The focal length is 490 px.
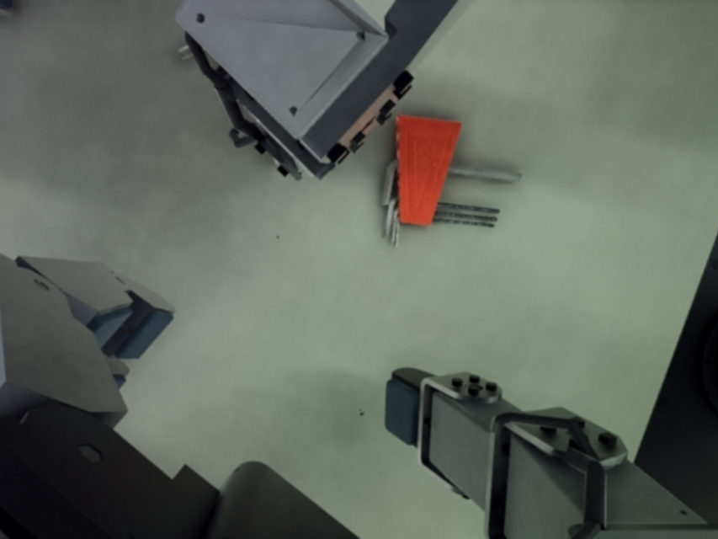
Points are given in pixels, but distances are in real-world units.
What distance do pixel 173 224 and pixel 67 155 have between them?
6.1 centimetres

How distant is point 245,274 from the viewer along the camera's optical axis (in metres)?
0.242

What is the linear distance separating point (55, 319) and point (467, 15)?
0.742 feet

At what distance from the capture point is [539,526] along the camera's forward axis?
0.123 m

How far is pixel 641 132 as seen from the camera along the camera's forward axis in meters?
0.249

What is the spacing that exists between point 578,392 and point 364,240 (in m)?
0.135

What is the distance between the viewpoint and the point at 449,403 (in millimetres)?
168

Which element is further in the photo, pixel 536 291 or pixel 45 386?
pixel 536 291

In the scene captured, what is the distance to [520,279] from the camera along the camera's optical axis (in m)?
0.250

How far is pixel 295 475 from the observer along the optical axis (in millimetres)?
250

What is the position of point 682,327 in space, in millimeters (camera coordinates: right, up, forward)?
(164, -29, 256)

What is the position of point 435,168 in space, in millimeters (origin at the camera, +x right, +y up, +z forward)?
(36, 48, 235)

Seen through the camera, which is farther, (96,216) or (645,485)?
(96,216)

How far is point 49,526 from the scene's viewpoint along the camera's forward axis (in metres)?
0.057

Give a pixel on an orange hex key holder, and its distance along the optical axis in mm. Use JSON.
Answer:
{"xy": [422, 165], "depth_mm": 234}

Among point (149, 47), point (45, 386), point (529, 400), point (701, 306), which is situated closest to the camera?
point (45, 386)

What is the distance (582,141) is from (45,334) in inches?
9.58

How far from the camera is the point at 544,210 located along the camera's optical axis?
0.248 metres
